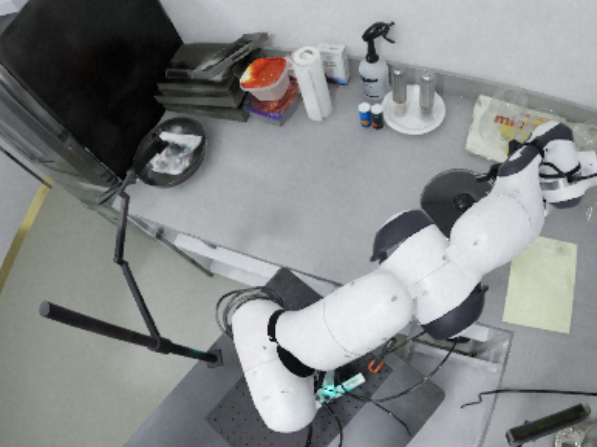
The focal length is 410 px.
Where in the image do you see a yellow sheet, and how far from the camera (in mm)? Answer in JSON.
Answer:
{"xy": [537, 296], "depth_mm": 1010}

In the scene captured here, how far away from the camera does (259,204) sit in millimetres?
1335

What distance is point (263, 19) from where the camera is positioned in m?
1.376

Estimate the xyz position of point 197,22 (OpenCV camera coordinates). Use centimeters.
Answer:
(-42.8, -82.3, 150.9)

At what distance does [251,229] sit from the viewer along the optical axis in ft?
4.281

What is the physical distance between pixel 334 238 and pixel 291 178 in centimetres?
26.5

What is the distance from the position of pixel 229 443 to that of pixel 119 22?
1.440 meters

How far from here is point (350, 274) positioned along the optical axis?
1172 mm

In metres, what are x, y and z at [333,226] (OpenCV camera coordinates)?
(0.106, 0.010, 1.245)

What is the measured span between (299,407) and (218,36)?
1455 mm

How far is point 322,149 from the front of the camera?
1368 millimetres

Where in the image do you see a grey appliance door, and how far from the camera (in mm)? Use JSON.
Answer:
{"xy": [45, 127], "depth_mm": 1143}

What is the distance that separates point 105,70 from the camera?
4.265 ft

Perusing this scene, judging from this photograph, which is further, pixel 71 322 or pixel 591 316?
pixel 591 316

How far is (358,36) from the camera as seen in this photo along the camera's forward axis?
4.244 feet

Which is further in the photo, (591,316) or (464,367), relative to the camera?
(464,367)

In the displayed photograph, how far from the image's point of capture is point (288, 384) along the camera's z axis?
2.147 ft

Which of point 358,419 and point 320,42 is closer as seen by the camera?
point 358,419

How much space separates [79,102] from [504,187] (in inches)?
52.01
